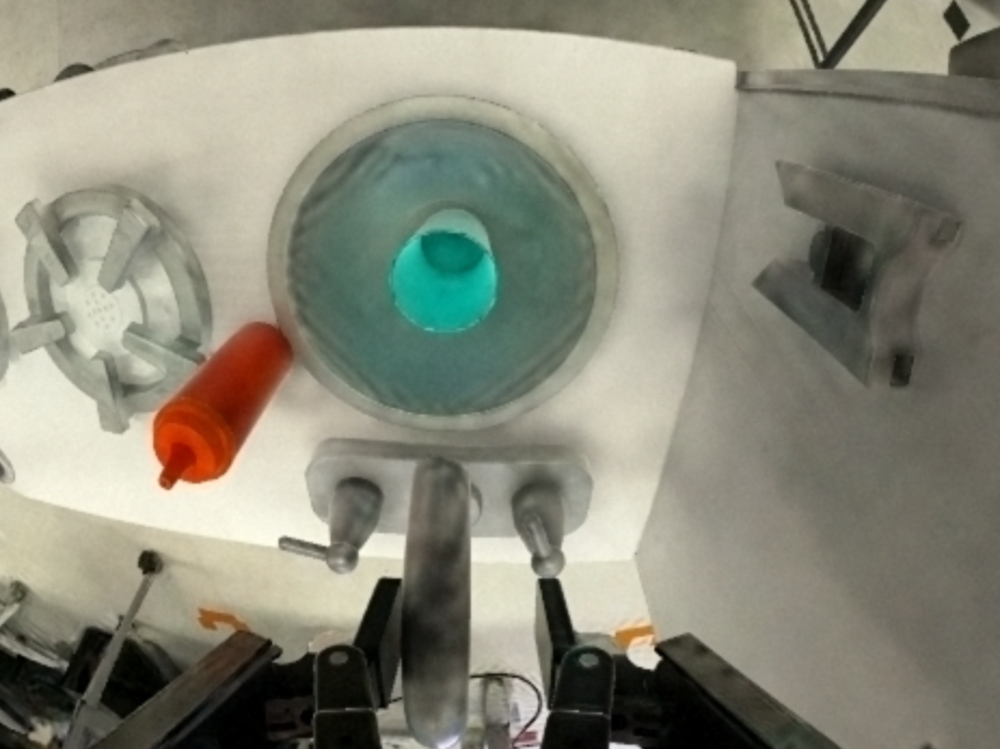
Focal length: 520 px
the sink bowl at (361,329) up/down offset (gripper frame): up by 0.074 meters
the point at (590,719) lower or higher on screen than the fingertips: lower
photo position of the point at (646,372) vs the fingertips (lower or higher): higher
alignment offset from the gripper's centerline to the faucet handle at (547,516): right by 0.036 meters, then down by 0.017 meters
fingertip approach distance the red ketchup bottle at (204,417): 0.025 meters
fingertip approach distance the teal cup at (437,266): 0.157 meters
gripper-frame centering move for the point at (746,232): right by 0.115 meters, then up by 0.121 meters
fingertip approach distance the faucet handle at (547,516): 0.102 meters
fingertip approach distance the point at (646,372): 0.117 meters
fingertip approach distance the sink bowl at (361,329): 0.142 meters
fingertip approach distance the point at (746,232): 0.064 meters
